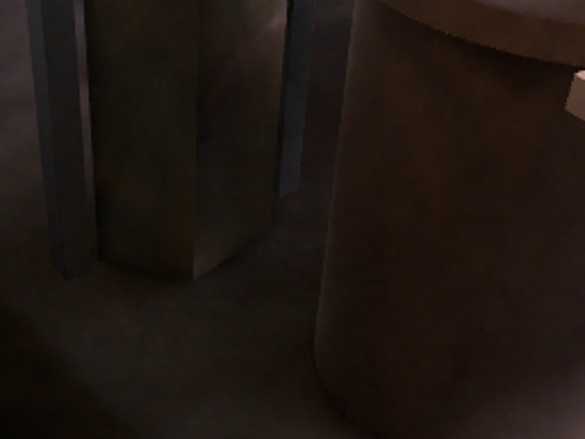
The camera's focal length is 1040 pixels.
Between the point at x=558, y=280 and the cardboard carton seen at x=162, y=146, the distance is 41.6 cm.
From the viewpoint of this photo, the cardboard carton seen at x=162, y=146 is 101.8 cm away.
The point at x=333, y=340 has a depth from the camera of 95.8 cm.
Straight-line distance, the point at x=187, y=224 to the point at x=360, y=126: 30.5 cm.
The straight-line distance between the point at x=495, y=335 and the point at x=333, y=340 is 18.1 cm.
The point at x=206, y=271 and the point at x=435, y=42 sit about 48.5 cm from each other.
